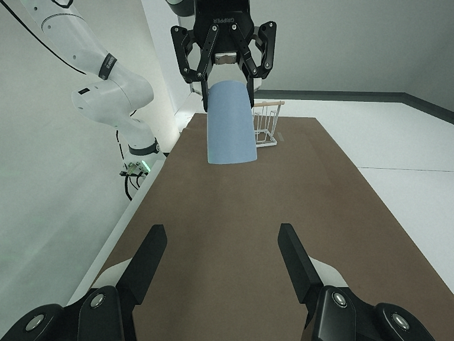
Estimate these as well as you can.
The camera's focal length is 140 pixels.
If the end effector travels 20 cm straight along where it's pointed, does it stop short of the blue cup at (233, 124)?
no
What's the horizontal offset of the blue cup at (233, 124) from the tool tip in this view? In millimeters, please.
12 mm right
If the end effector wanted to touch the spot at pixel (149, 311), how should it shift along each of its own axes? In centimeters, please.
15.6 cm left, 29.9 cm down, 3.8 cm forward
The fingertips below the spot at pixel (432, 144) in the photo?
yes
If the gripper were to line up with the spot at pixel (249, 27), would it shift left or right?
right
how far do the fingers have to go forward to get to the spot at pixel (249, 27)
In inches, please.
6.4 in
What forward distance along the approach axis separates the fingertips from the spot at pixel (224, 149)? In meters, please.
0.089 m
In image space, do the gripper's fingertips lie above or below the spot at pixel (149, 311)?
above
